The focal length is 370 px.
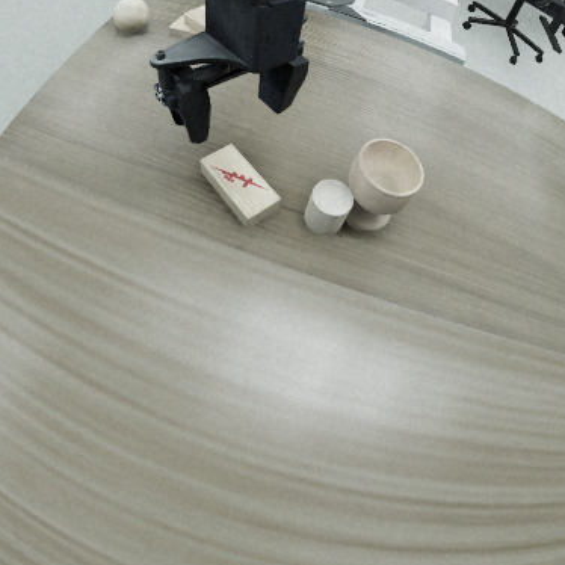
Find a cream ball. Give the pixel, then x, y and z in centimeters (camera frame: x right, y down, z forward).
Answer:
(135, 8), at (-15.5, -28.0, 28.6)

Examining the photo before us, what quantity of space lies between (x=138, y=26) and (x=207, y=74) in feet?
0.831

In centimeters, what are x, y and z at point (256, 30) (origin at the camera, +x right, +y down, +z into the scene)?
(-1.0, -10.6, 13.0)

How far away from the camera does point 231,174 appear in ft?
0.837

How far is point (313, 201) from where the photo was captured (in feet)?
0.787

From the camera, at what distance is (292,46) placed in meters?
0.150

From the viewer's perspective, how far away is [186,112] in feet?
0.572

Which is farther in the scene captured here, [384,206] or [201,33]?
[384,206]

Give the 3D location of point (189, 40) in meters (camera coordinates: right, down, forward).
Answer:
(-0.047, -0.122, 0.155)

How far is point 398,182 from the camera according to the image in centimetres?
24.8

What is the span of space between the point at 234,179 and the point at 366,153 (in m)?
0.095

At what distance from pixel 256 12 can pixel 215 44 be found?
4.1 cm

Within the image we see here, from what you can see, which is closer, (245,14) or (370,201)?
(245,14)

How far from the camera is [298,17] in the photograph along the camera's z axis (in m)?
0.135

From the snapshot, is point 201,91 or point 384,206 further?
point 384,206

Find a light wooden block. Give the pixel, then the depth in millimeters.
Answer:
[231, 179], 254 millimeters

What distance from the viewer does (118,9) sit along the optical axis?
0.283 meters

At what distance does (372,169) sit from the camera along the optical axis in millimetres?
249

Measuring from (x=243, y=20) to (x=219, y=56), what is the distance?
2.5cm

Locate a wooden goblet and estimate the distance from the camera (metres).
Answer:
[385,165], 0.248 metres

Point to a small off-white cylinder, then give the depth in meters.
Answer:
(328, 192), 0.243 meters
